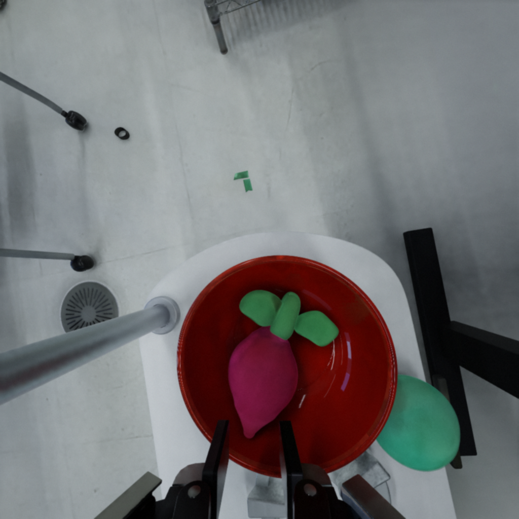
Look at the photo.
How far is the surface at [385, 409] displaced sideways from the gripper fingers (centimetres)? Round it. Right: 9 cm
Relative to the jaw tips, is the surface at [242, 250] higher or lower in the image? Higher
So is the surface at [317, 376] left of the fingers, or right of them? Right
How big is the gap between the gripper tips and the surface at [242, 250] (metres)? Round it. 0.16 m
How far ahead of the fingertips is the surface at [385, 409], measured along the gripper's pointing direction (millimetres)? 17 mm
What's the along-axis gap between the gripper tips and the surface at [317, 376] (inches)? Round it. 3 in
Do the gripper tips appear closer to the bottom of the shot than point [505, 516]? No
